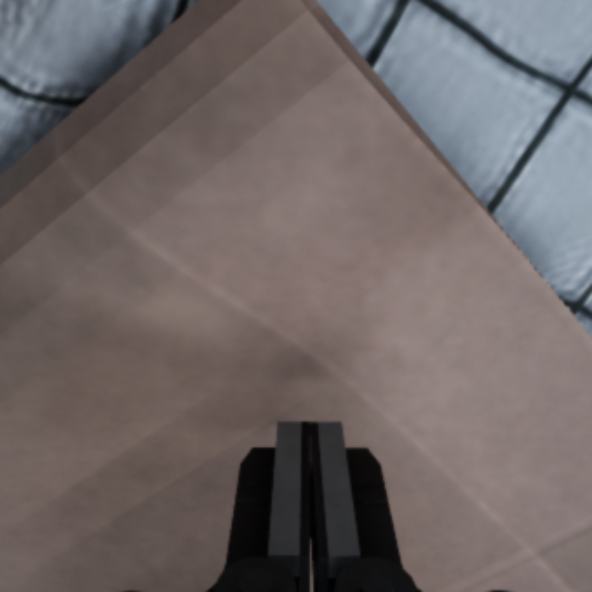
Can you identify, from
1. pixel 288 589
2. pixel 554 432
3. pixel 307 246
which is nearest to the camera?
pixel 288 589

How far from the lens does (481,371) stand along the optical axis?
0.165 metres

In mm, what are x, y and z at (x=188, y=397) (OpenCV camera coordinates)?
(-25, 22, 162)

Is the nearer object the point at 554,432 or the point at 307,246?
the point at 307,246

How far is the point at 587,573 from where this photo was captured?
0.683 feet

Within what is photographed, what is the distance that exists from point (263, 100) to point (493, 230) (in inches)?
2.32

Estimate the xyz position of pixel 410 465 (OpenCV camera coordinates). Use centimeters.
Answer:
(3.0, 4.2, 18.4)

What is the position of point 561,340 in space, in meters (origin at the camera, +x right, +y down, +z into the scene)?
(0.062, 0.009, 0.159)

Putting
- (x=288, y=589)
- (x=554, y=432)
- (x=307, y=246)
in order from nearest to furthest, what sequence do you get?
1. (x=288, y=589)
2. (x=307, y=246)
3. (x=554, y=432)

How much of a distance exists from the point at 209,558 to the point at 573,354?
0.381 feet

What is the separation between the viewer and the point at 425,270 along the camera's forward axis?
0.142 m

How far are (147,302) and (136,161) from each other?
0.108ft

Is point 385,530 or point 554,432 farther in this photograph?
point 554,432

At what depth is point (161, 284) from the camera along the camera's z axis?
0.131 meters

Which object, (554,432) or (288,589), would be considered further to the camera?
(554,432)

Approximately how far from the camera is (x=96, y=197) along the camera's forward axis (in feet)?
0.382

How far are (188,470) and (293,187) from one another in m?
0.094

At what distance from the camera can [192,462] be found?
0.591 ft

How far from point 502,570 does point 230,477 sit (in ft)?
0.279

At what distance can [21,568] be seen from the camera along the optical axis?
8.07 inches

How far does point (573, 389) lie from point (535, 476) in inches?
1.20

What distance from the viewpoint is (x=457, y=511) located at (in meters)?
0.195

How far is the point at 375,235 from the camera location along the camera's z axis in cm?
13.2
